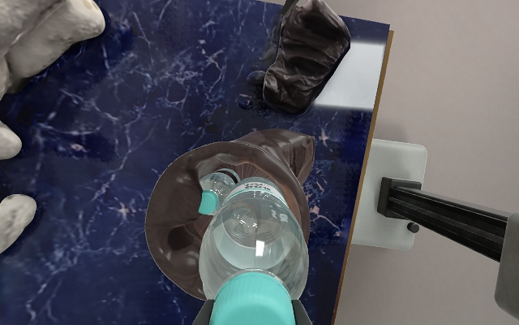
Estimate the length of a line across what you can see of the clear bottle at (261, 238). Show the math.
True size ≈ 5.6 cm
Endpoints: (202, 238), (304, 238)
Apparent size = 304 - 202 = 102 px
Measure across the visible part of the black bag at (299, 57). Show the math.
True size ≈ 22.8 cm
Endpoints: (268, 106), (331, 9)
Apparent size = √((331 - 268)² + (106 - 9)²) = 116 px
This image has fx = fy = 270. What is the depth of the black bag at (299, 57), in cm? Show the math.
Distance = focal length · true size / apparent size = 270 · 22.8 / 116 = 53.1 cm
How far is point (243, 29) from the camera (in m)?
0.562
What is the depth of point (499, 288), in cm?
43.5
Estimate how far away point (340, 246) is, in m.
0.583
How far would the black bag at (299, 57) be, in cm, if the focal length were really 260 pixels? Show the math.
Distance = focal length · true size / apparent size = 260 · 22.8 / 116 = 51.1 cm
